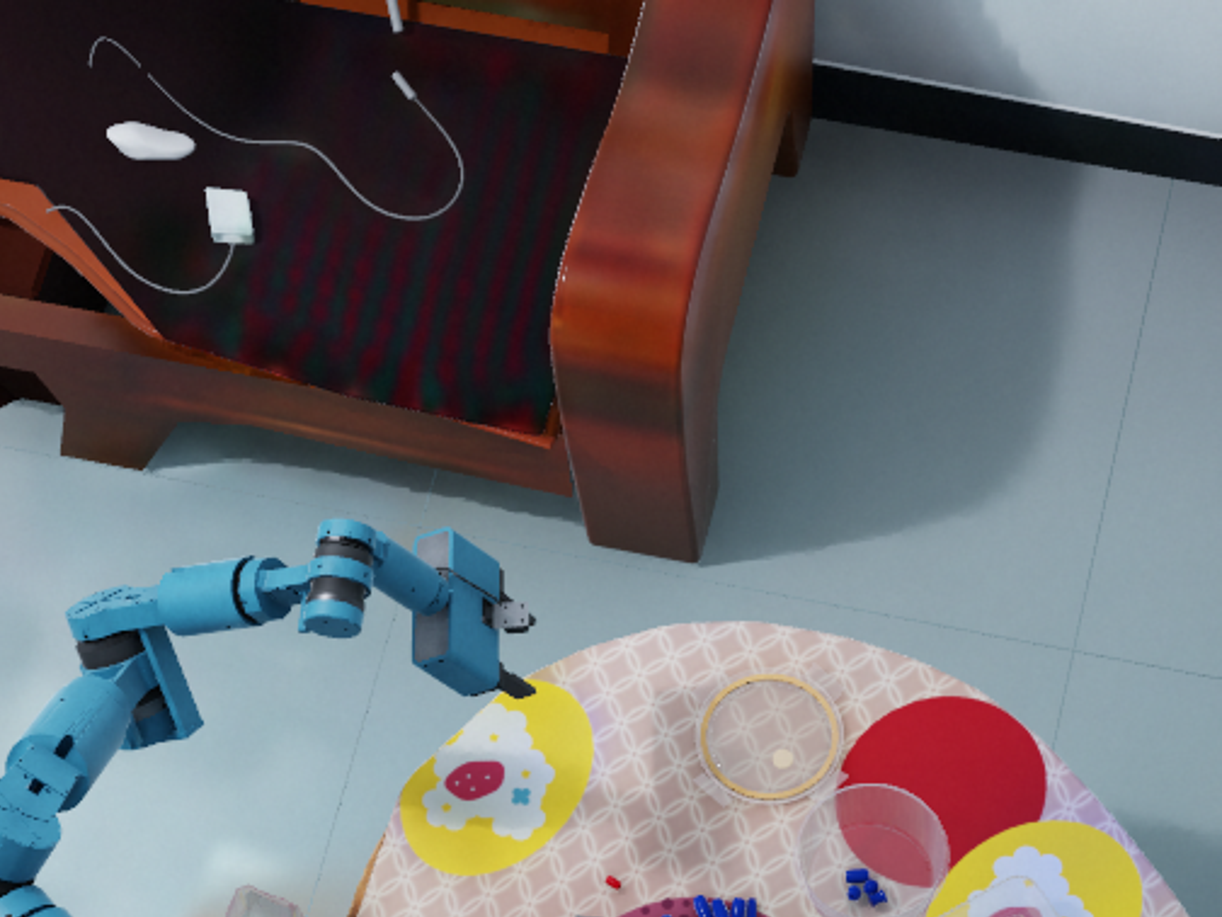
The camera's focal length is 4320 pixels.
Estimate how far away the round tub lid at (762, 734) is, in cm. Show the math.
Physical size ≈ 15.2 cm
Opposite edges: (696, 736), (843, 732)
Size in the image = √((843 - 696)² + (736 - 732)²) = 147 px
Distance from the camera = focal length · physical size / size in the image = 4320 · 15.2 / 147 = 446.7 cm
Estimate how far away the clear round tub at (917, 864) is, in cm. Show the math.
Physical size ≈ 16.0 cm
Opposite edges: (817, 912), (925, 803)
Size in the image = √((925 - 817)² + (912 - 803)²) = 153 px
Distance from the camera = focal length · physical size / size in the image = 4320 · 16.0 / 153 = 451.8 cm
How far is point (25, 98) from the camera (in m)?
5.13
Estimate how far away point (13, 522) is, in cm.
529.6
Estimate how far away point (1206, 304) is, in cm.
529.7
